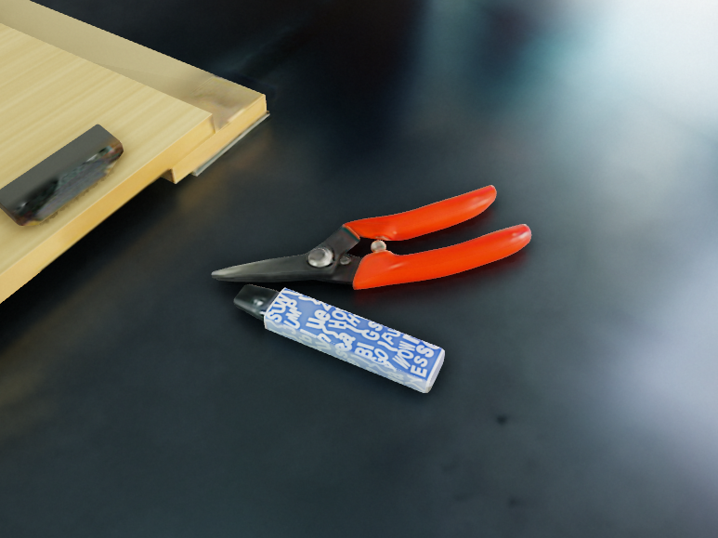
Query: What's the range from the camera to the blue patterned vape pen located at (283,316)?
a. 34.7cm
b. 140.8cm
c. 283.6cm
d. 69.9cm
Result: a
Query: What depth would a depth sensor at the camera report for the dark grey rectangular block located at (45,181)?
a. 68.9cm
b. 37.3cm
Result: b
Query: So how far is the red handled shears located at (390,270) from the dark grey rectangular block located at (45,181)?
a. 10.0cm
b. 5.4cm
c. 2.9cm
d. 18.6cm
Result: d
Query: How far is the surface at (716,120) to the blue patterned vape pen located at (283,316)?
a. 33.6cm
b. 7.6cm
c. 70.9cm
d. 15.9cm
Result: a
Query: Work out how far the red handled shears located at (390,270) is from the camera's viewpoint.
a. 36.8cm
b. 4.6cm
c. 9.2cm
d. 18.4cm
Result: a
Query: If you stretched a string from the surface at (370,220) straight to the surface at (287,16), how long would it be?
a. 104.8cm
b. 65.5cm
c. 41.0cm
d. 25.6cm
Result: d
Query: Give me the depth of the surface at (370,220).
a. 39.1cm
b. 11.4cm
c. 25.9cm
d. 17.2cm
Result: a
